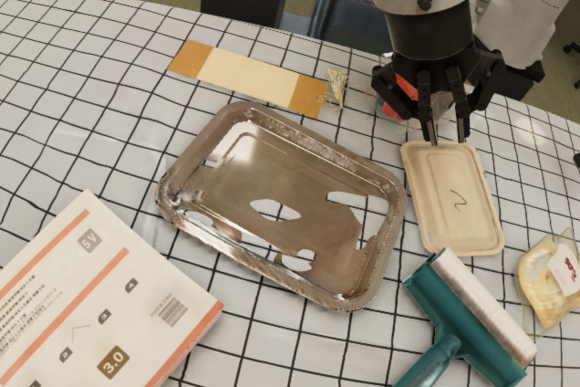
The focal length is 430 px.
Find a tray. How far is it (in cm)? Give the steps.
Pixel: (296, 168)
Edge pixels: (184, 149), (390, 256)
Size in the image = sqrt((390 - 184)^2 + (256 - 149)^2) = 232 px
Actual size: about 25.0 cm
Depth = focal length * actual size / size in the image = 430 * 25.0 / 232 = 46.3 cm
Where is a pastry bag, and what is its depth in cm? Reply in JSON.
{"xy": [537, 277], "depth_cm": 43.1}
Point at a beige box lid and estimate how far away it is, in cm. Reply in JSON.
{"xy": [439, 203], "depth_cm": 50.2}
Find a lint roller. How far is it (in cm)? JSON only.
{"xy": [471, 308], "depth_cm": 38.8}
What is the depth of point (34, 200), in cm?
39.3
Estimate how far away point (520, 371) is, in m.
0.351
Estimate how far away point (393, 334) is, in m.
0.399
